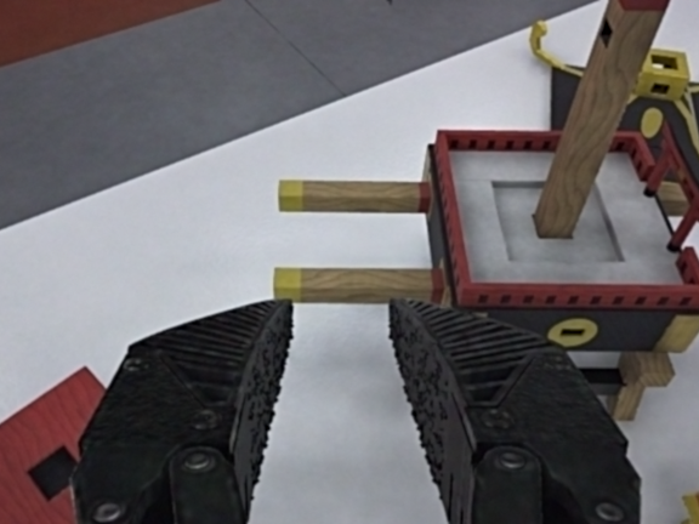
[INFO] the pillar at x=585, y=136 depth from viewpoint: 0.303 meters
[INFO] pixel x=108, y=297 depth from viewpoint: 0.411 meters
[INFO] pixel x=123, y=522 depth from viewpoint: 0.090 meters
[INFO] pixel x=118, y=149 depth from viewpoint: 1.713 meters
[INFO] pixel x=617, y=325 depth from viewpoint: 0.323 meters
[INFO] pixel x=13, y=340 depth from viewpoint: 0.388 meters
